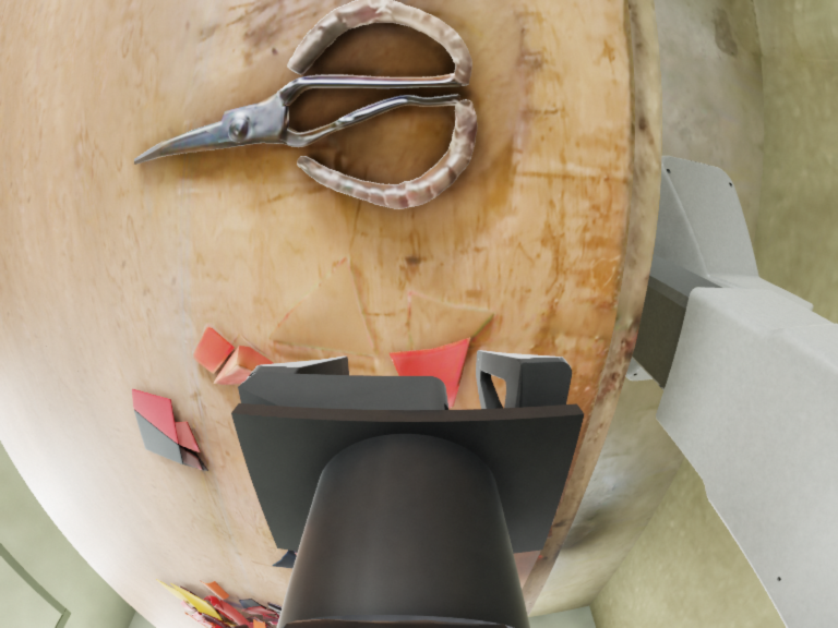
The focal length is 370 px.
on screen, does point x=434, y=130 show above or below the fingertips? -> Point x=434, y=130 appears above the fingertips in the image.
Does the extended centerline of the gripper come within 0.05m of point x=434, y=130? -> No
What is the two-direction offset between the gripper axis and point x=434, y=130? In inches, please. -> To line the gripper up with point x=434, y=130 in its own frame, it should move 0.5in to the right and 5.1in up.
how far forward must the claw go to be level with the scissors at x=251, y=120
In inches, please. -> About 1.1in, forward only.
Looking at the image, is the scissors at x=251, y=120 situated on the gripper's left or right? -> The answer is left.
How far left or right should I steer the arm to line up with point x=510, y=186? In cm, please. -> Roughly 5.9cm to the right for point x=510, y=186.
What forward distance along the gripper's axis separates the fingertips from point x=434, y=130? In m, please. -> Close to 0.038m.
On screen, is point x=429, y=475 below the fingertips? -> Yes.
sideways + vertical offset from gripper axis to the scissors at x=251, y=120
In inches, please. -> The gripper should go 3.8in to the left and 5.6in up.
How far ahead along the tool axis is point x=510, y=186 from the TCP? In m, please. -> Estimated 0.040m.
